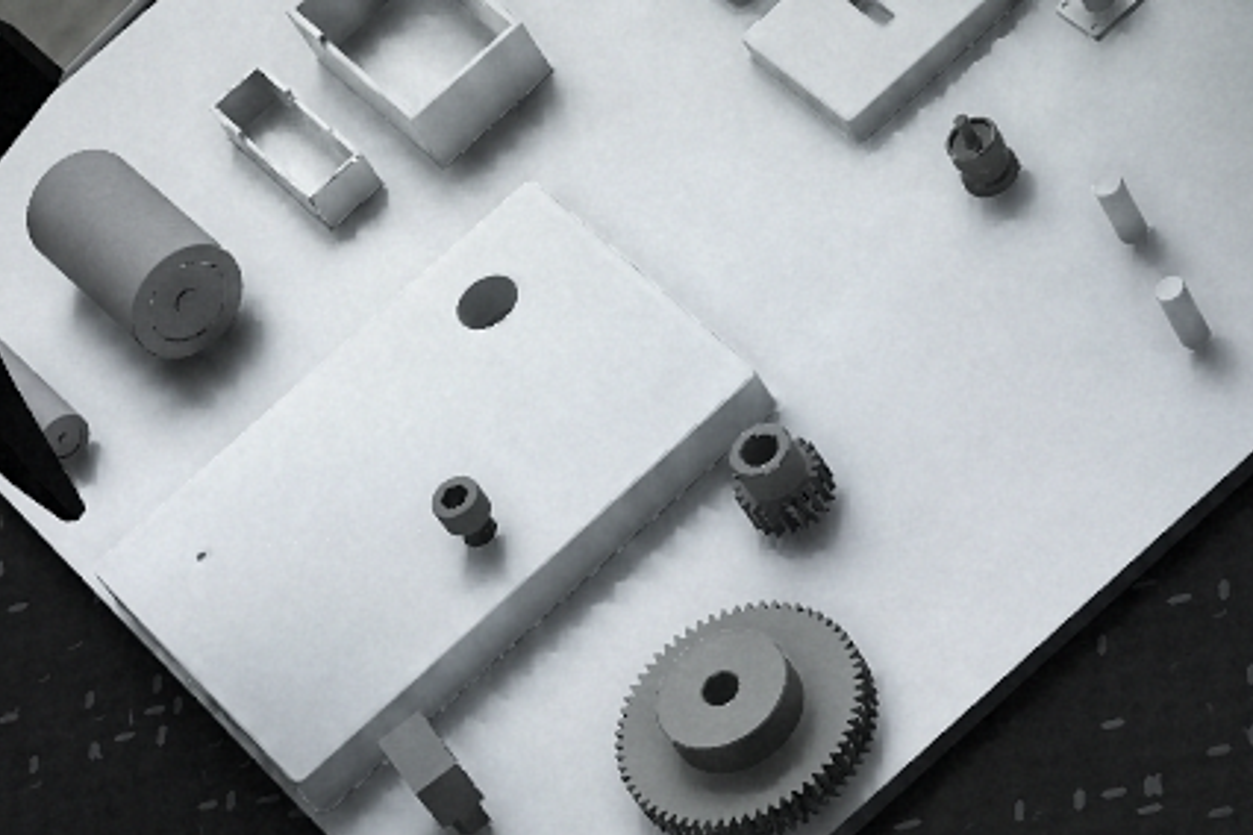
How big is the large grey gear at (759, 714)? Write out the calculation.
Actual size ≈ 6.3 cm
Opposite edges: (639, 805), (854, 644)
Size in the image = √((854 - 639)² + (805 - 644)²) = 269 px
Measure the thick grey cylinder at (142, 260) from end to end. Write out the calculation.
Actual size ≈ 6.5 cm
Opposite edges: (44, 173), (223, 332)
Size in the image = √((223 - 44)² + (332 - 173)²) = 239 px
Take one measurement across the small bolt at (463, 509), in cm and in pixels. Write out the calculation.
Actual size ≈ 1.8 cm
Opposite edges: (443, 482), (487, 541)
Size in the image = √((487 - 443)² + (541 - 482)²) = 74 px
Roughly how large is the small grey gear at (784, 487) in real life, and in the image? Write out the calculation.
Actual size ≈ 2.7 cm
Opposite edges: (747, 431), (808, 523)
Size in the image = √((808 - 747)² + (523 - 431)²) = 110 px
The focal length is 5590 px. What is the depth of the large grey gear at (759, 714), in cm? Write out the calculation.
Distance = focal length · actual size / size in the image = 5590 · 6.3 / 269 = 130.9 cm
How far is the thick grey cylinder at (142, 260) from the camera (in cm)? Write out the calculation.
Distance = focal length · actual size / size in the image = 5590 · 6.5 / 239 = 152.0 cm
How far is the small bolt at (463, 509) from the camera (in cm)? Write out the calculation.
Distance = focal length · actual size / size in the image = 5590 · 1.8 / 74 = 136.0 cm
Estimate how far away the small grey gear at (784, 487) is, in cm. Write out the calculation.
Distance = focal length · actual size / size in the image = 5590 · 2.7 / 110 = 137.2 cm
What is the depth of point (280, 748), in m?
1.35
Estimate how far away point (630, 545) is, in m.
1.36
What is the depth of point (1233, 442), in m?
1.30
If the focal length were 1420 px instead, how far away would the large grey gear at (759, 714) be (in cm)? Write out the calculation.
Distance = focal length · actual size / size in the image = 1420 · 6.3 / 269 = 33.3 cm
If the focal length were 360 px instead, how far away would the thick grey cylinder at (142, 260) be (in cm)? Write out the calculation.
Distance = focal length · actual size / size in the image = 360 · 6.5 / 239 = 9.8 cm
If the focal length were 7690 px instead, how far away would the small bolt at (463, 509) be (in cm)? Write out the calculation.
Distance = focal length · actual size / size in the image = 7690 · 1.8 / 74 = 187.1 cm
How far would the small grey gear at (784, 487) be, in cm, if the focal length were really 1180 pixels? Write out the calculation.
Distance = focal length · actual size / size in the image = 1180 · 2.7 / 110 = 29.0 cm
